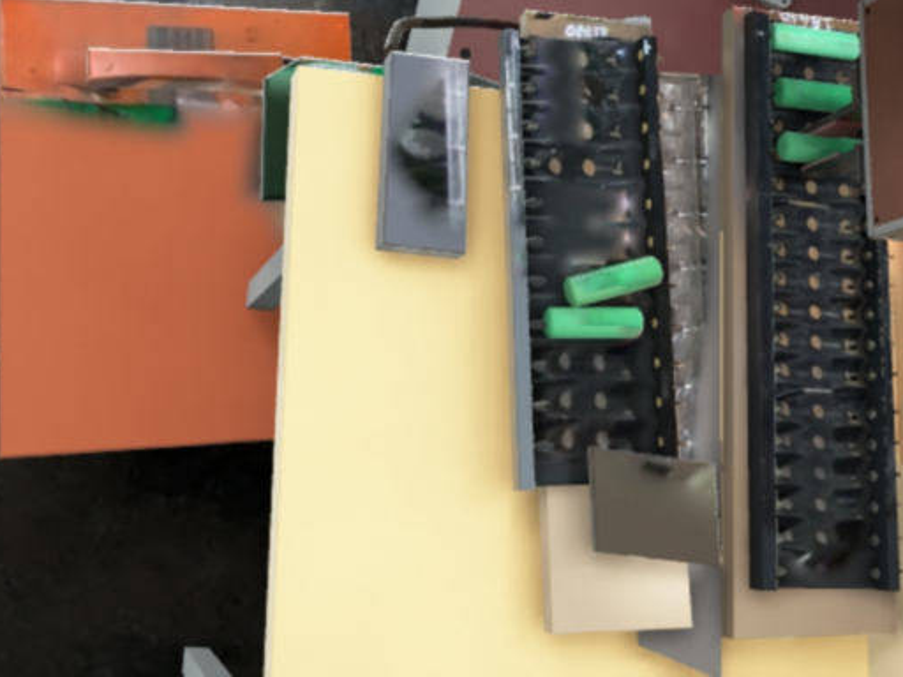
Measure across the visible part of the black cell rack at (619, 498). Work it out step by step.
Actual size ≈ 39.9 cm
Edge pixels: (583, 17), (624, 630)
Apparent size = sqrt((624 - 583)^2 + (630 - 17)^2) = 614 px
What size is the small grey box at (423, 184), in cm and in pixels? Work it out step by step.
Actual size ≈ 13.2 cm
Edge pixels: (420, 255), (429, 56)
Apparent size = sqrt((429 - 420)^2 + (255 - 56)^2) = 199 px
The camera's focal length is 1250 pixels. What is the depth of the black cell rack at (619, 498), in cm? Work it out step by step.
Distance from the camera = focal length * actual size / apparent size = 1250 * 39.9 / 614 = 81.2 cm
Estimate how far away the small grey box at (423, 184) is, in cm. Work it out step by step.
Distance from the camera = focal length * actual size / apparent size = 1250 * 13.2 / 199 = 82.9 cm
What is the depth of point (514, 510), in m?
0.808
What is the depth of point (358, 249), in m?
0.806
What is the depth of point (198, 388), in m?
1.237
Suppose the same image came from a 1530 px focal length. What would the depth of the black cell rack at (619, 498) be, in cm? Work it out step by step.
Distance from the camera = focal length * actual size / apparent size = 1530 * 39.9 / 614 = 99.4 cm
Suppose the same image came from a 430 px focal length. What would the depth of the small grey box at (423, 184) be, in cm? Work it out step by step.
Distance from the camera = focal length * actual size / apparent size = 430 * 13.2 / 199 = 28.5 cm
